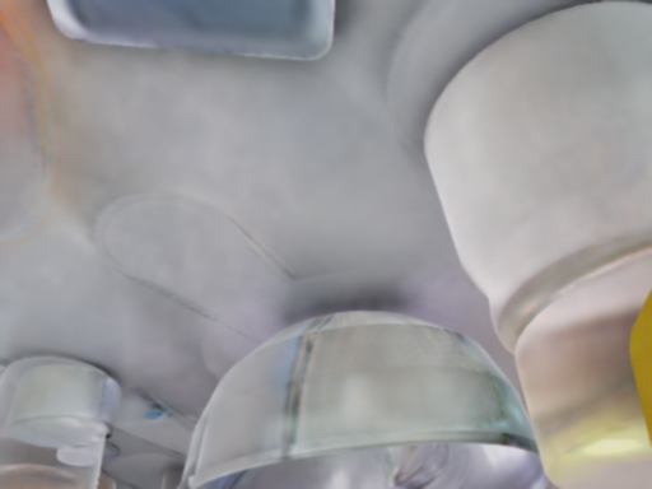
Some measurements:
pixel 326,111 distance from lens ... 21.6 centimeters
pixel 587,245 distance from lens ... 14.1 centimeters
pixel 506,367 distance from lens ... 38.3 centimeters
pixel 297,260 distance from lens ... 28.8 centimeters
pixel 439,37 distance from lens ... 19.3 centimeters
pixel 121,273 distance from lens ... 29.3 centimeters
